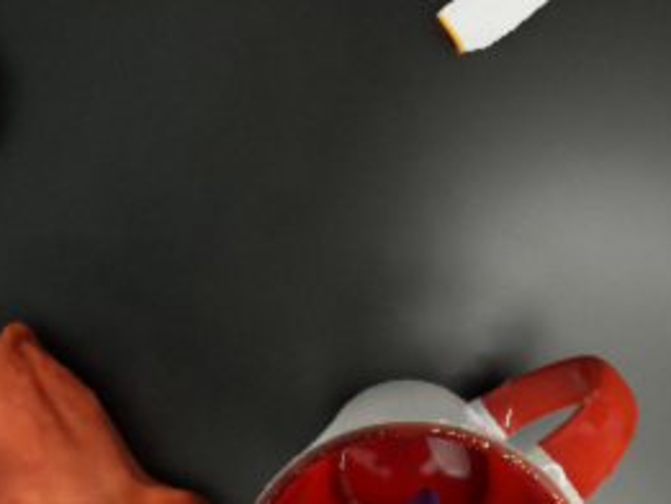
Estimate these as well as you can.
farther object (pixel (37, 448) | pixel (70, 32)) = pixel (70, 32)
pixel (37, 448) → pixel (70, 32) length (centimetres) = 17.9
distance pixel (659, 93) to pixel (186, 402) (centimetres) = 24.0
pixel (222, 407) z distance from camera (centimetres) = 24.4
